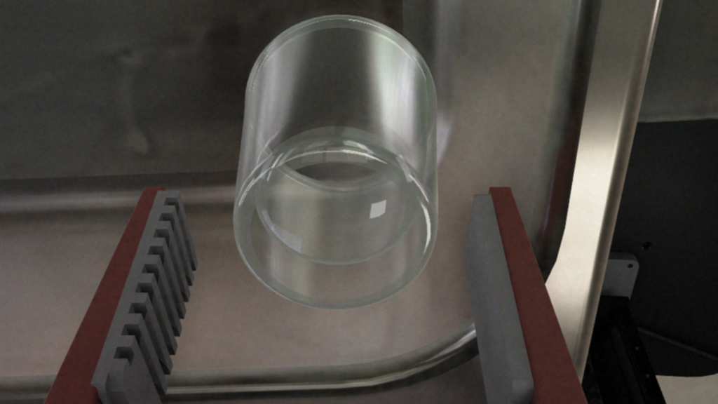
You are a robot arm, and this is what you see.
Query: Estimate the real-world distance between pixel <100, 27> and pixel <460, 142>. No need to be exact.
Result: 0.10 meters
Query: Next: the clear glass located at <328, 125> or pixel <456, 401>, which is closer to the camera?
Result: the clear glass located at <328, 125>
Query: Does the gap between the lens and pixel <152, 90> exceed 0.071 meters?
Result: yes
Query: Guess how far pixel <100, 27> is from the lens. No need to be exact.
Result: 0.16 meters
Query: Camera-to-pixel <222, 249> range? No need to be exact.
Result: 0.18 meters
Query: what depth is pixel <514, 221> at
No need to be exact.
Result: 0.11 meters
